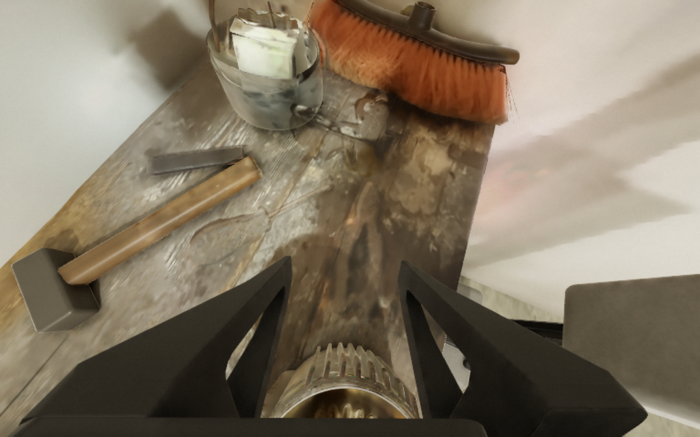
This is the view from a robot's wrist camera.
3D dist the spot at pixel column 334, row 411 to the dark grey flat bar at column 156, row 169: 38 centimetres
depth of the orange bristle brush at column 376, row 34: 35 centimetres
range to the hammer at column 43, row 273: 25 centimetres
3D distance between the spot at pixel column 110, row 388 and the orange bristle brush at column 376, row 34: 45 centimetres
estimated depth of the spot at pixel column 49, row 329: 24 centimetres
spatial distance the spot at pixel column 49, row 329 to the hammer at column 43, row 273: 6 centimetres
the spot at pixel column 340, row 415 distance from viewpoint: 17 centimetres
depth of the dark grey flat bar at column 156, row 169: 33 centimetres
